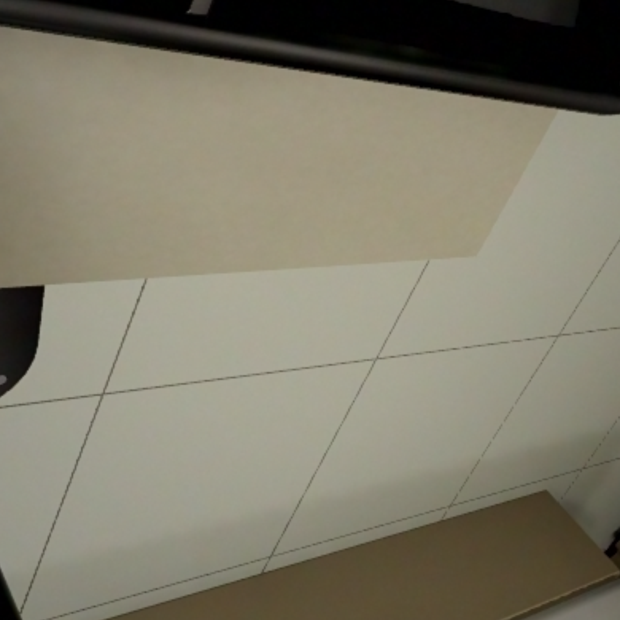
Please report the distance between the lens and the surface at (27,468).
161.0cm
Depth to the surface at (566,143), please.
185.8cm
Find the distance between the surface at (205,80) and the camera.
25.6cm
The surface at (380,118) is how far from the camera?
30.4cm
